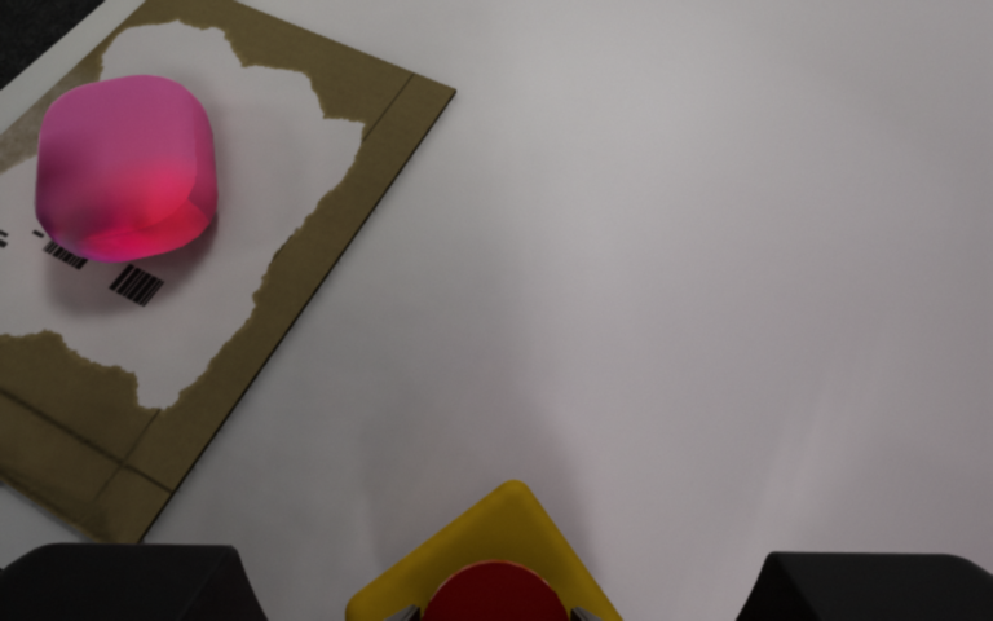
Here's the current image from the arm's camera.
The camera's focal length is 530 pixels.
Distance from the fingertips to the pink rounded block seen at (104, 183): 10 inches.
